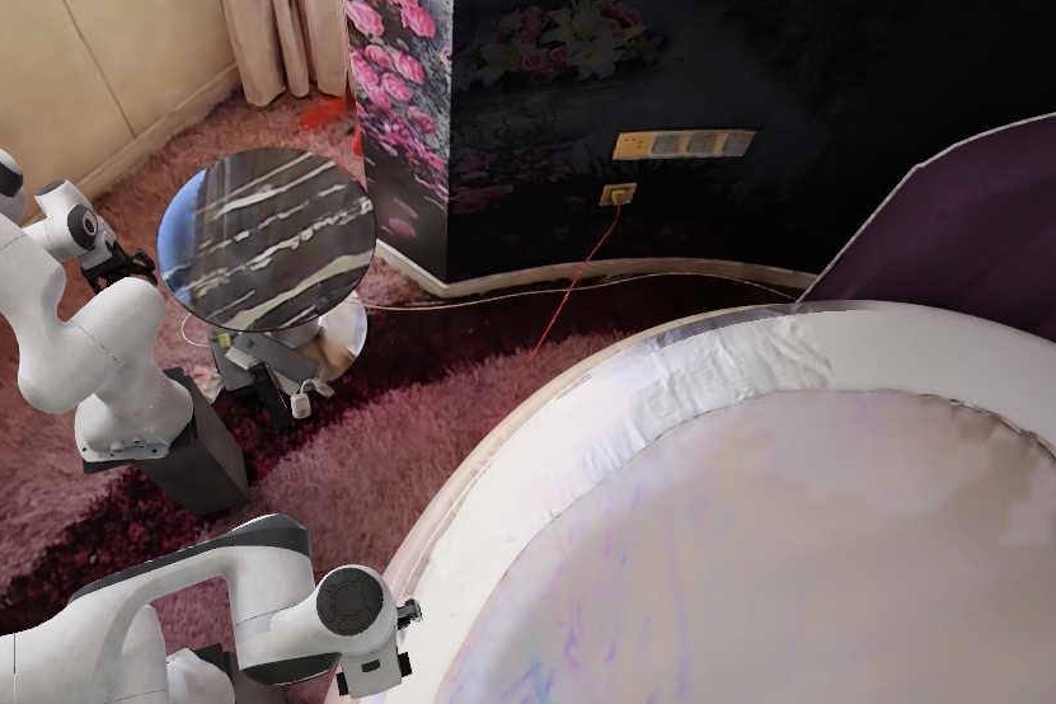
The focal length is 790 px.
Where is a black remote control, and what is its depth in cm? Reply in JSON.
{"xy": [263, 379], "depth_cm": 209.6}
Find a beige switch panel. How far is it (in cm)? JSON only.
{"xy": [649, 149], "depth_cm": 186.8}
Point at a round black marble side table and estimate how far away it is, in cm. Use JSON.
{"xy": [300, 238], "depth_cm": 181.9}
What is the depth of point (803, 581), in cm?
146.6
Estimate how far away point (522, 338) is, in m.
2.284
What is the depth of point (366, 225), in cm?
184.5
